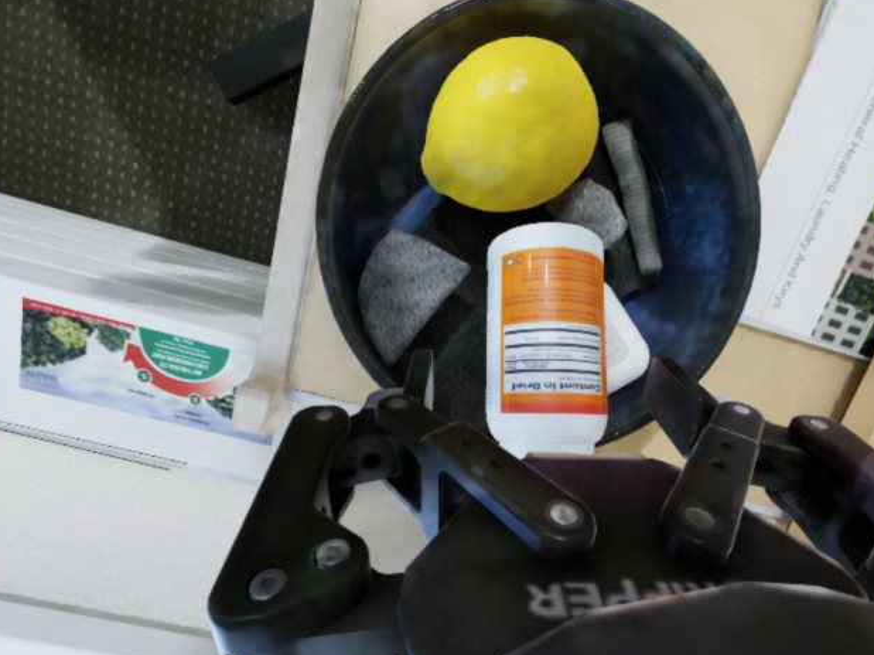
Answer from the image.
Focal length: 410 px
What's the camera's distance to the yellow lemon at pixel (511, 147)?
about 15.0cm

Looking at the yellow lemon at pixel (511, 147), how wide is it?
about 6.5cm

